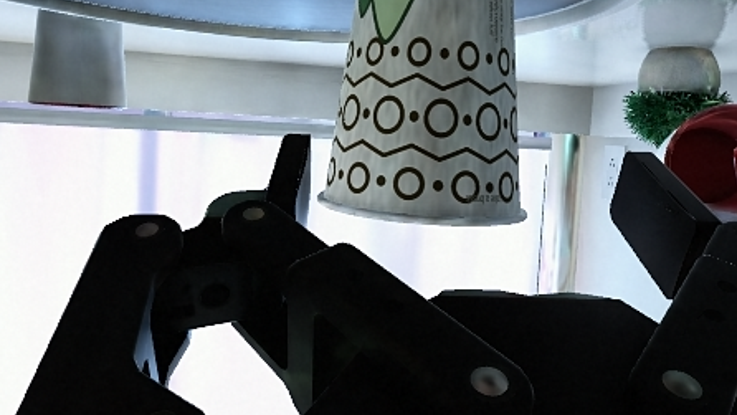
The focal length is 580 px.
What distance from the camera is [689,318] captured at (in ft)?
0.292

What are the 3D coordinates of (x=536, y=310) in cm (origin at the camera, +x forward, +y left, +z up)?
(9.9, -2.8, -1.7)

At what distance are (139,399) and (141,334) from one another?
0.014 m

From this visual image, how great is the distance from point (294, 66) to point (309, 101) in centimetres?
7.3

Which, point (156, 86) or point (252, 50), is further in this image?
point (156, 86)

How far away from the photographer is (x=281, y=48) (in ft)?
2.944

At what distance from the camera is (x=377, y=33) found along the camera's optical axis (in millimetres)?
218

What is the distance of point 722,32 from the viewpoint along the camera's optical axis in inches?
21.99

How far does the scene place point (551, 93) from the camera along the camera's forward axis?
1221 millimetres

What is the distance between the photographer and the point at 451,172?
0.212 meters

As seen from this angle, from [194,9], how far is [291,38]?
101mm

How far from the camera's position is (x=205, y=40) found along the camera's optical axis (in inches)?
33.61

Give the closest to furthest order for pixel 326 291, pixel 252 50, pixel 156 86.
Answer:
pixel 326 291, pixel 252 50, pixel 156 86

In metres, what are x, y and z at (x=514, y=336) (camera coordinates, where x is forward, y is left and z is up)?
(0.093, -0.023, -0.020)

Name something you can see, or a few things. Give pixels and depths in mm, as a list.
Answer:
- patterned paper cup [460,121]: 211 mm

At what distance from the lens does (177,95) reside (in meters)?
1.089

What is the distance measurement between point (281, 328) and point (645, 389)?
0.068 metres
